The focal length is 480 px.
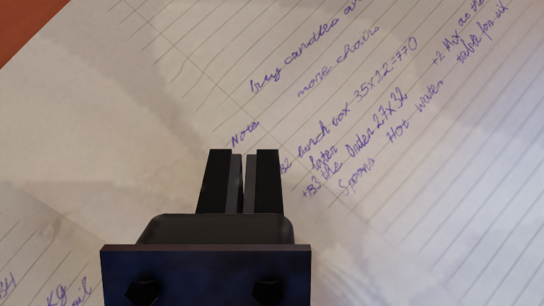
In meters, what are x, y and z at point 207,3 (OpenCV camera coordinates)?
(-0.025, -0.059, 0.189)

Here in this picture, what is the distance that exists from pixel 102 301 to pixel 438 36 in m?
0.16

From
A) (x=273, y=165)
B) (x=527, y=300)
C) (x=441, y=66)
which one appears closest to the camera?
(x=273, y=165)

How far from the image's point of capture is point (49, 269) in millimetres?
160

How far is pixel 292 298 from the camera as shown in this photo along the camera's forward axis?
6.3 cm

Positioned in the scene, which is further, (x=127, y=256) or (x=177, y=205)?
(x=177, y=205)

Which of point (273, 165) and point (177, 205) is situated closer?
point (273, 165)

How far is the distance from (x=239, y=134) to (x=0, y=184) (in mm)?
86

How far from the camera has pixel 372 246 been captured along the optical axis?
0.17 meters

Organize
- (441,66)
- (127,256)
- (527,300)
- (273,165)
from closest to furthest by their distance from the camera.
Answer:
(127,256), (273,165), (527,300), (441,66)

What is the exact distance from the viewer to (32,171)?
172mm

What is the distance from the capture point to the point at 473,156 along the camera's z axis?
184mm

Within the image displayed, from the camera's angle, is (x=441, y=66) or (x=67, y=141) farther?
(x=441, y=66)

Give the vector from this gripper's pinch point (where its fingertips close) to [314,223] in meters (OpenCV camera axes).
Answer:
(0.024, 0.015, 0.017)

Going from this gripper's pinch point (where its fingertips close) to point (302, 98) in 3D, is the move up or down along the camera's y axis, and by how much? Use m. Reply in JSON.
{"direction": "up", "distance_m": 0.031}

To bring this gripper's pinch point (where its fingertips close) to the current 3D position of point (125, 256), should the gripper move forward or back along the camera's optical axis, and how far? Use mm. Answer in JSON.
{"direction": "back", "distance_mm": 93}

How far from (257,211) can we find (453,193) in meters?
0.09

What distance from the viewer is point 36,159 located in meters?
0.17

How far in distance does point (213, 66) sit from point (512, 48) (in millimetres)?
127

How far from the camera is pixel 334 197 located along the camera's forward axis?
0.570 feet

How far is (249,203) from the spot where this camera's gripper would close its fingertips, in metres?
0.03

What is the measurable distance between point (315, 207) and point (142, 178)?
0.206ft

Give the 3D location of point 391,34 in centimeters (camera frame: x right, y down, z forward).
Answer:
(4.8, -4.8, 19.5)

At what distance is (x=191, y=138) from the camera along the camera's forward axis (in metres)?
0.17

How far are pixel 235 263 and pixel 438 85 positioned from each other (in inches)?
6.00

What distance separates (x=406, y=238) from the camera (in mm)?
173

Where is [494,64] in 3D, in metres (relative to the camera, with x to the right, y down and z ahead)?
(0.092, -0.037, 0.199)
